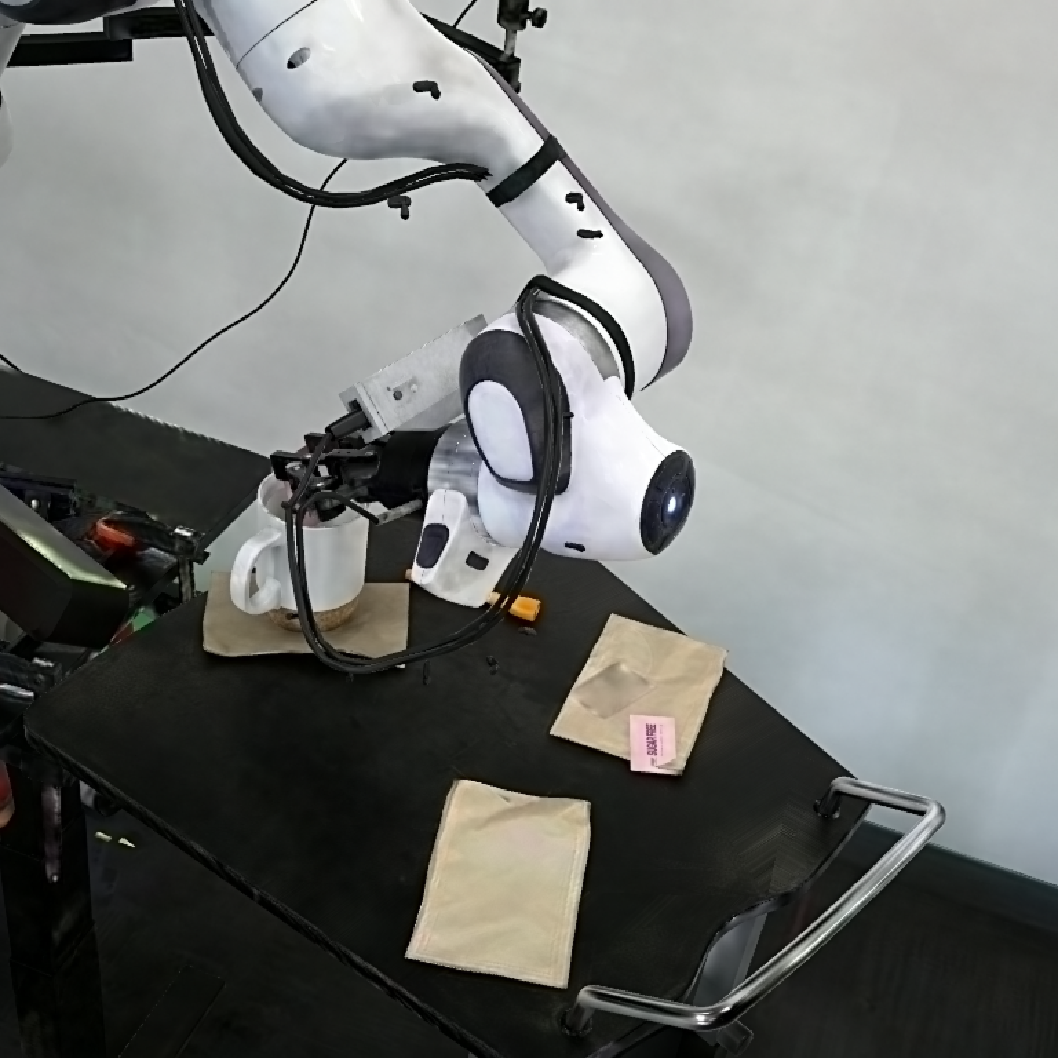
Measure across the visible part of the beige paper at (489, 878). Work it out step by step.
Actual span ≈ 10.7 cm
Opposite edges: (428, 867), (579, 895)
Apparent span = √((579 − 428)² + (895 − 867)²) = 154 px
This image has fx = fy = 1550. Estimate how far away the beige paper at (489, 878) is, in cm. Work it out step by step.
Distance = focal length × actual span / apparent span = 1550 × 10.7 / 154 = 107.7 cm
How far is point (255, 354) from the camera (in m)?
2.29
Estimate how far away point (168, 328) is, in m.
2.32
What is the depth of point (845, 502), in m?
2.11
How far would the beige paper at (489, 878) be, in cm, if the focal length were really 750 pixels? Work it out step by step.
Distance = focal length × actual span / apparent span = 750 × 10.7 / 154 = 52.1 cm
